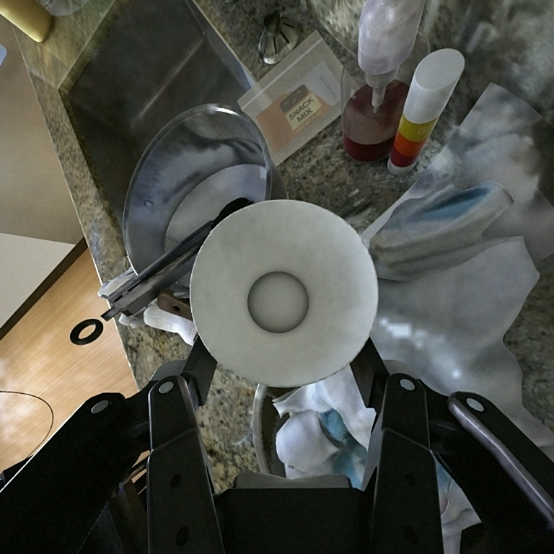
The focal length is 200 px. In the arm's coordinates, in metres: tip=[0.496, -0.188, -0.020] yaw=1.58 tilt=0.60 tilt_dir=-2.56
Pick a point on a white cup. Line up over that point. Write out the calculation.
White cup: pixel (293, 316)
Spot straight below the gripper: (306, 310)
Gap right in the picture ≈ -0.011 m
Gap up in the picture ≈ -0.005 m
Picture right, in the arm's axes = (cos(yaw), sin(yaw)) = (cos(1.58), sin(1.58)) = (-0.009, 1.000)
Picture up, in the arm's axes = (-sin(yaw), cos(yaw)) = (-1.000, -0.009)
Move = gap right · picture right + gap up · picture up = -0.011 · (-0.009, 1.000) + (-0.005) · (-1.000, -0.009) = (0.005, -0.011) m
New position = tip + move = (0.496, -0.188) + (0.005, -0.011) = (0.501, -0.199) m
Length of the move = √(0.005² + (-0.011)²) = 0.012 m
Already lined up (within 0.02 m)? 0.012 < 0.02, so yes
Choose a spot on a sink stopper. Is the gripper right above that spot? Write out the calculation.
Sink stopper: pixel (274, 37)
Spot straight below the gripper: (306, 310)
Gap right in the picture ≈ -0.057 m
Gap up in the picture ≈ 0.393 m
Picture right, in the arm's axes = (cos(yaw), sin(yaw)) = (cos(1.58), sin(1.58)) = (-0.009, 1.000)
Picture up, in the arm's axes = (-sin(yaw), cos(yaw)) = (-1.000, -0.009)
Move = gap right · picture right + gap up · picture up = -0.057 · (-0.009, 1.000) + 0.393 · (-1.000, -0.009) = (-0.392, -0.061) m
New position = tip + move = (0.496, -0.188) + (-0.392, -0.061) = (0.104, -0.249) m
Length of the move = √((-0.392)² + (-0.061)²) = 0.397 m
Lined up (within 0.02 m)? 0.397 ≥ 0.02, so no
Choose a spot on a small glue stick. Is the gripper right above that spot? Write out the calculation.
Small glue stick: pixel (433, 78)
Spot straight below the gripper: (306, 310)
Gap right in the picture ≈ 0.099 m
Gap up in the picture ≈ 0.169 m
Picture right, in the arm's axes = (cos(yaw), sin(yaw)) = (cos(1.58), sin(1.58)) = (-0.009, 1.000)
Picture up, in the arm's axes = (-sin(yaw), cos(yaw)) = (-1.000, -0.009)
Move = gap right · picture right + gap up · picture up = 0.099 · (-0.009, 1.000) + 0.169 · (-1.000, -0.009) = (-0.170, 0.097) m
New position = tip + move = (0.496, -0.188) + (-0.170, 0.097) = (0.326, -0.091) m
Length of the move = √((-0.170)² + 0.097²) = 0.196 m
Lined up (within 0.02 m)? 0.196 ≥ 0.02, so no
